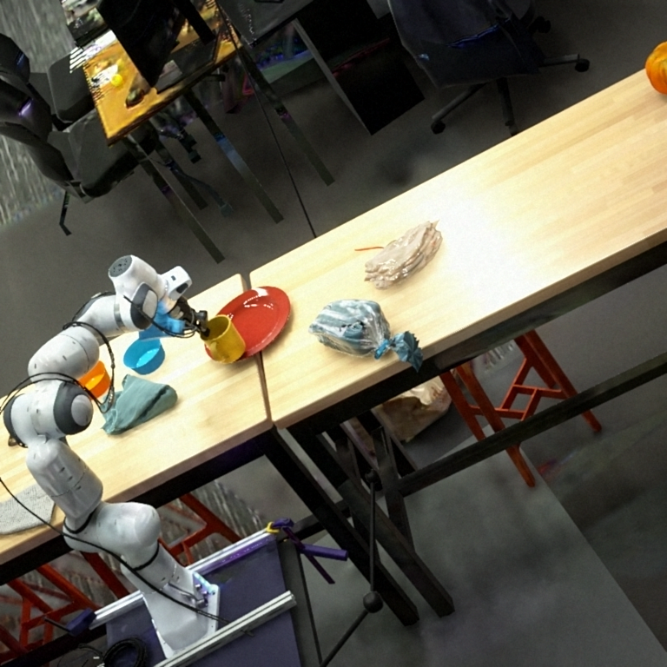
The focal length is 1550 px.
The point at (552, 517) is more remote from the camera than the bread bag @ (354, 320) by 0.71 m.
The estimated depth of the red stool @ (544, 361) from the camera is 4.35 m.
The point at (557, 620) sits 4.17 m from the camera.
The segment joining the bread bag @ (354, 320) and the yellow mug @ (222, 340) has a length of 0.38 m.
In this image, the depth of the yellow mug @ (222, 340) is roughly 3.90 m.
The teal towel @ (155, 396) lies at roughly 3.99 m from the camera.
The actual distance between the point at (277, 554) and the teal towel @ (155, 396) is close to 0.55 m.
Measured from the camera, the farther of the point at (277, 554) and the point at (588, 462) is the point at (588, 462).
